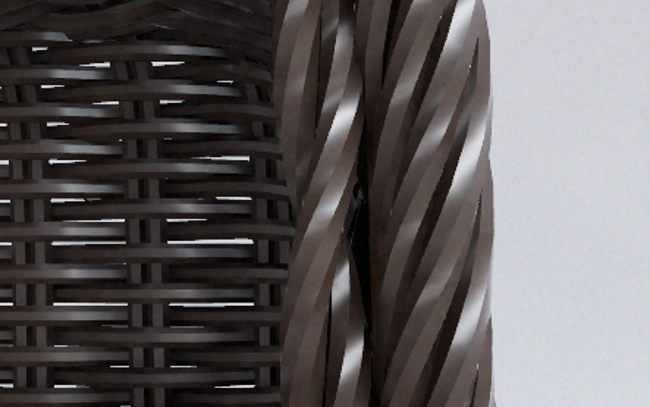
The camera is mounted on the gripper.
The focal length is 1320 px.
Question: Estimate the distance from the camera to point 143,60. Use a full sentence.
Answer: The z-distance from the camera to point 143,60 is 8 inches.

Question: Of point 56,271 and point 590,152, which has the smaller depth? Use a full sentence.
Answer: For point 56,271 versus point 590,152, closer to the camera is point 56,271.

Question: If I'm looking through this camera, how far away is point 339,300? Use a full sentence.
Answer: The range from the camera to point 339,300 is 4 inches.

Question: What's the distance from my viewpoint to point 288,113? Use a full sentence.
Answer: The range from the camera to point 288,113 is 4 inches.

Question: Please report the distance between the lens and point 286,369. Use a full sentence.
Answer: The picture puts point 286,369 at a depth of 4 inches.

